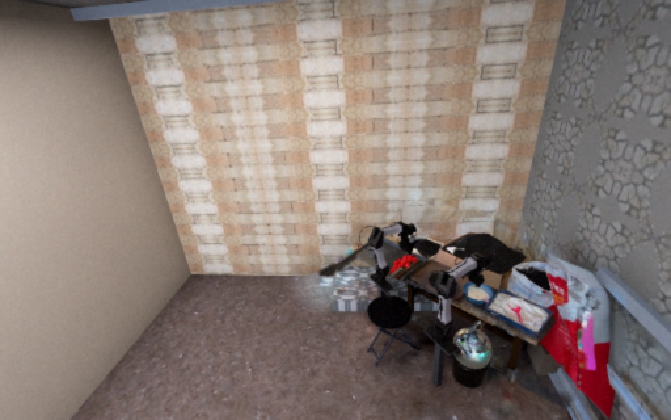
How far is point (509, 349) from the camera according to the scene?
2175 millimetres

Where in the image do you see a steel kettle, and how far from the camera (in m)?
(477, 348), 1.862 m

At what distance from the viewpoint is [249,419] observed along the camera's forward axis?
6.348 ft

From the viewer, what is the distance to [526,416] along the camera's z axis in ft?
5.915

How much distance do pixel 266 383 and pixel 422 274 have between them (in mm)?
1361

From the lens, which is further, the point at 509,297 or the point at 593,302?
the point at 509,297

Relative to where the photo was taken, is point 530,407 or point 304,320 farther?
point 304,320

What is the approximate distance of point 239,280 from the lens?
127.24 inches

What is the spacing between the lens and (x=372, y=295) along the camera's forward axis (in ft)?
8.889

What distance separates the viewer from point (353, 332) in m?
2.499

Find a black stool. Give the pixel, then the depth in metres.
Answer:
(379,310), 2.160 metres

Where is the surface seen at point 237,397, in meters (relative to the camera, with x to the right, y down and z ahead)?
(-0.647, 1.238, 2.076)

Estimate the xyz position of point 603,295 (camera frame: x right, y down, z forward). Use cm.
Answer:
(139.3, 44.6, 162.8)

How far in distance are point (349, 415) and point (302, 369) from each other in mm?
469

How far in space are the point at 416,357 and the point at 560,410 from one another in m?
0.848

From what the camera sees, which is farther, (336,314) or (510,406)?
(336,314)

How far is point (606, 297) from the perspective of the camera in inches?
64.02

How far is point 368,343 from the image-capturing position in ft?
7.849

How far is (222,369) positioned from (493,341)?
6.485 feet
